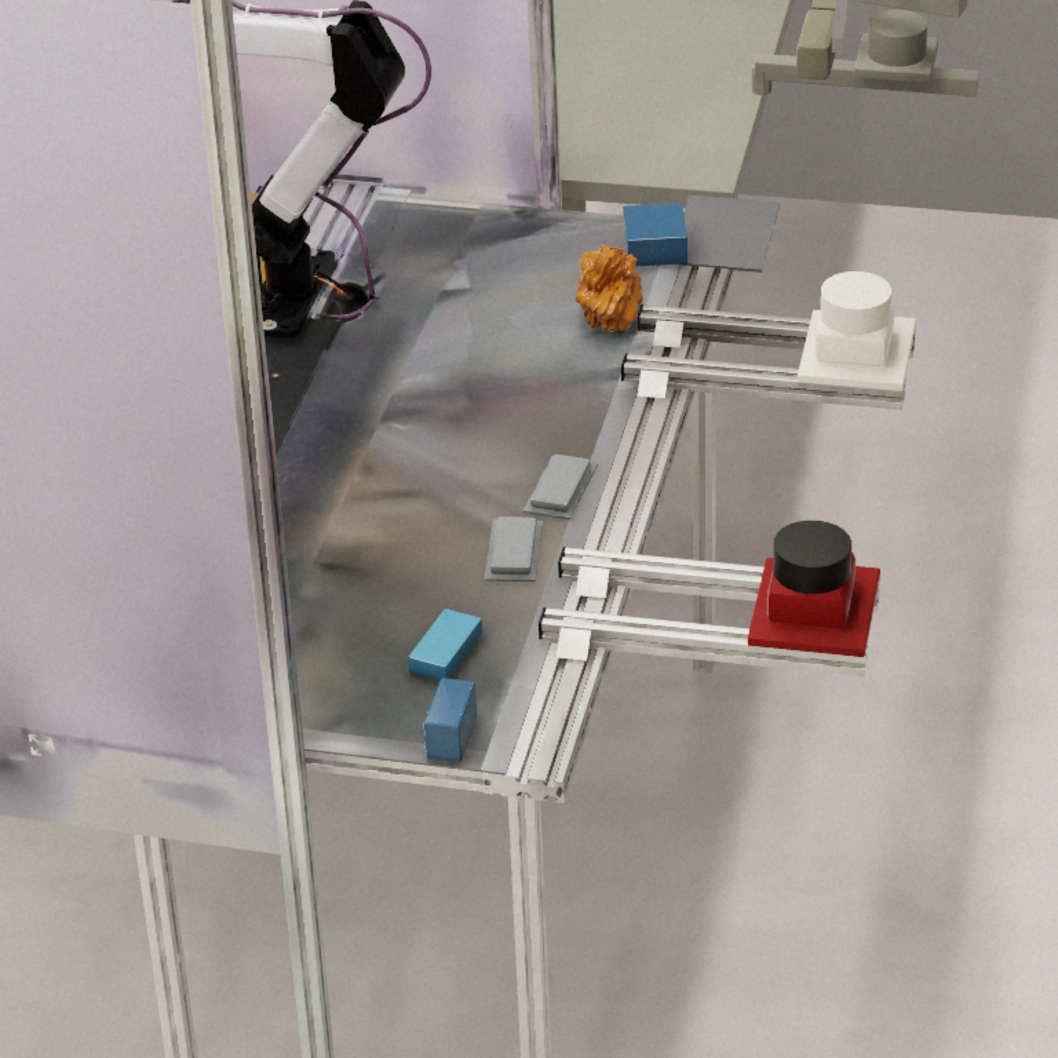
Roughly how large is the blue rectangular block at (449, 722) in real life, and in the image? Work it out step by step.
Actual span ≈ 9.2 cm
Edge pixels: (445, 760), (455, 679)
Span in the image = √((455 − 445)² + (760 − 679)²) = 82 px
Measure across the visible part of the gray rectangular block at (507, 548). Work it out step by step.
Actual span ≈ 6.0 cm
Edge pixels: (489, 546), (538, 553)
Span in the image = √((538 − 489)² + (553 − 546)²) = 49 px
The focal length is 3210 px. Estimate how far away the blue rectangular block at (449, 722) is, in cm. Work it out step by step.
Depth = focal length × actual span ÷ span in the image = 3210 × 9.2 ÷ 82 = 360.1 cm
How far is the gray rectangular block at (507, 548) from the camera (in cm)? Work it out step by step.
Depth = focal length × actual span ÷ span in the image = 3210 × 6.0 ÷ 49 = 393.1 cm
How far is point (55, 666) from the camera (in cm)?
348.4
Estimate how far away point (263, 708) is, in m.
3.450
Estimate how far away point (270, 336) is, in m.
4.173
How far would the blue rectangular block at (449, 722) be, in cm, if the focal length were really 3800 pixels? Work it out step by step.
Depth = focal length × actual span ÷ span in the image = 3800 × 9.2 ÷ 82 = 426.3 cm
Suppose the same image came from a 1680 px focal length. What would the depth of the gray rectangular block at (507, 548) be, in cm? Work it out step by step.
Depth = focal length × actual span ÷ span in the image = 1680 × 6.0 ÷ 49 = 205.7 cm
